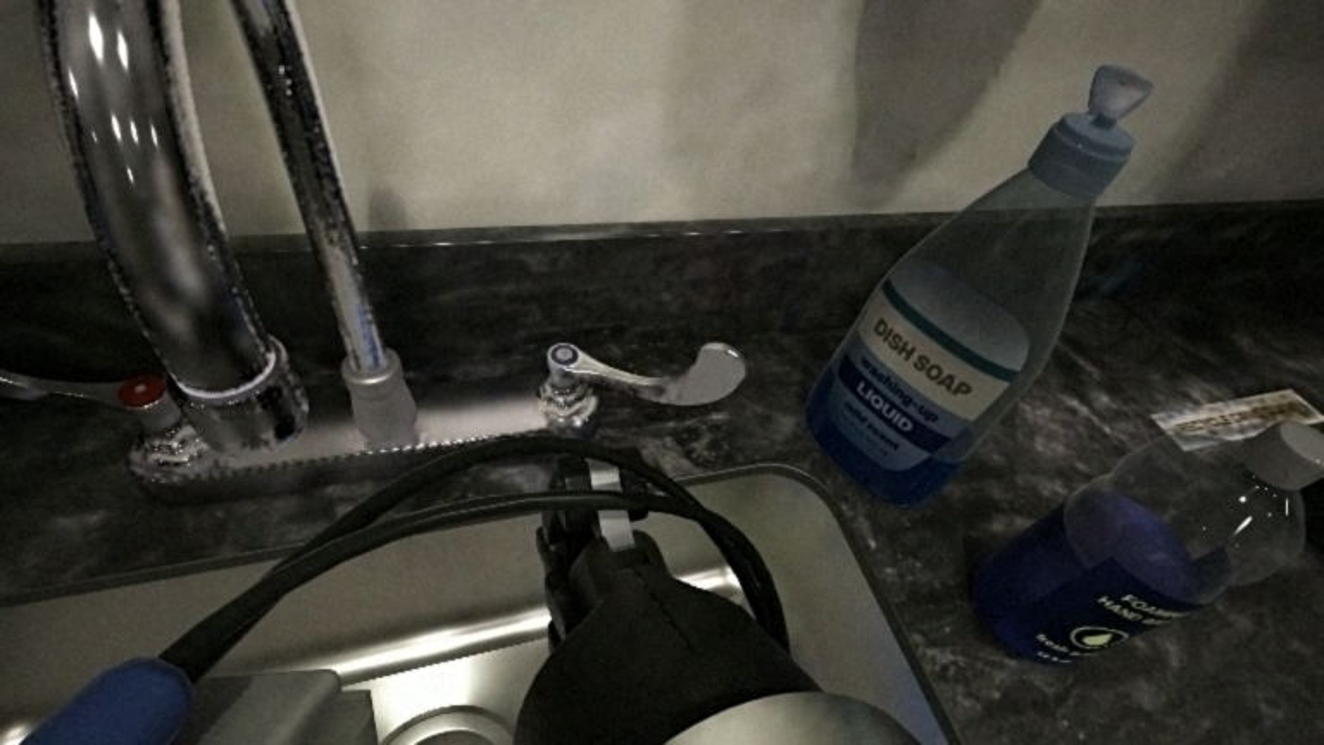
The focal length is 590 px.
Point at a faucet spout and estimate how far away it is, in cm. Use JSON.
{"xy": [231, 368], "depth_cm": 11.8}
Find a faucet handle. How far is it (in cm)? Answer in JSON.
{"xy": [692, 388], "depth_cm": 33.2}
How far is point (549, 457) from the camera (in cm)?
37.4
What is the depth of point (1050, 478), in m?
0.428
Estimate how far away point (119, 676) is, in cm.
7.1
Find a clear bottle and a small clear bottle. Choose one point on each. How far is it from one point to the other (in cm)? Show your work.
Clear bottle: at (992, 269), depth ≈ 27.3 cm
Small clear bottle: at (1076, 607), depth ≈ 28.9 cm
Offset in the image plane ≈ 17.0 cm
Depth offset = 28.9 - 27.3 = 1.6 cm
Total distance = √(offset in the image plane² + depth offset²) = √(17.0² + 1.6²) = 17.1 cm
